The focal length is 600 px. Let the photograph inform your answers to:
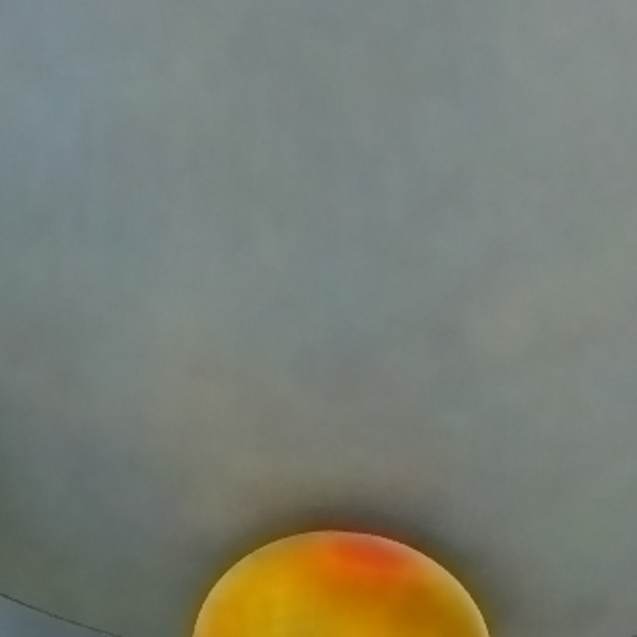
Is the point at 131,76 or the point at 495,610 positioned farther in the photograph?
the point at 495,610

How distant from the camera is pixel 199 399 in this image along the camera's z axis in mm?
124

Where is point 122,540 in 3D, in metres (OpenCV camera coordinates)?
(-0.052, 0.058, 0.144)

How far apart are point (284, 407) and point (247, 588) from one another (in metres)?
0.038

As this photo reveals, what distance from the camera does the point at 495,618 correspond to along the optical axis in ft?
0.467

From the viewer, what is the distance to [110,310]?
11.8 centimetres

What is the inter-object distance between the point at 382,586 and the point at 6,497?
10.8cm

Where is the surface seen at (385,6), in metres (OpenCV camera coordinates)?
(0.010, -0.052, 0.090)

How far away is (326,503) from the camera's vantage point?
0.429ft

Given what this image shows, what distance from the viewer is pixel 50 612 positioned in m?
0.164

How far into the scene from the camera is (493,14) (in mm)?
89

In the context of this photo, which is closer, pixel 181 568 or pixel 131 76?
pixel 131 76

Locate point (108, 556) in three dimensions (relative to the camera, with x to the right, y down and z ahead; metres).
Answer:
(-0.058, 0.065, 0.148)

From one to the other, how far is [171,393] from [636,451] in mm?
103

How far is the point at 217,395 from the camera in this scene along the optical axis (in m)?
0.123

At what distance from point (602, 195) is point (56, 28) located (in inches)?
4.26

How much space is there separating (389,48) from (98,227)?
0.213 ft

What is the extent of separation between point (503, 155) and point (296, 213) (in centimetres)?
3.8

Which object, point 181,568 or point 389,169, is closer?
point 389,169

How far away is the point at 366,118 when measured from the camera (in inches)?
3.87

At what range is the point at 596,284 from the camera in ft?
0.343
